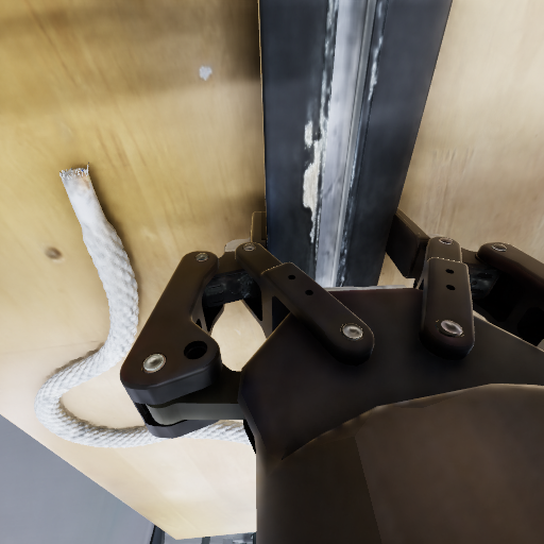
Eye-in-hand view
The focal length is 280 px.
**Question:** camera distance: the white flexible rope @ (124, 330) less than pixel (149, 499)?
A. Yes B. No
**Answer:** A. Yes

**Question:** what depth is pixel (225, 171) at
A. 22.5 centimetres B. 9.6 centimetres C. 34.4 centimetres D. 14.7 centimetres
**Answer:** D. 14.7 centimetres

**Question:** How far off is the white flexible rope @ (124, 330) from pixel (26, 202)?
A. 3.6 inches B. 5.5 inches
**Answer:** A. 3.6 inches

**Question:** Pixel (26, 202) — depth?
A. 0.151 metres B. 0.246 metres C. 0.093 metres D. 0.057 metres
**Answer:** A. 0.151 metres

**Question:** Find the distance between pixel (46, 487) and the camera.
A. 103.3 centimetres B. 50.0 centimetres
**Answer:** B. 50.0 centimetres

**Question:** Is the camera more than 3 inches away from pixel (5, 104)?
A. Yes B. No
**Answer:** A. Yes

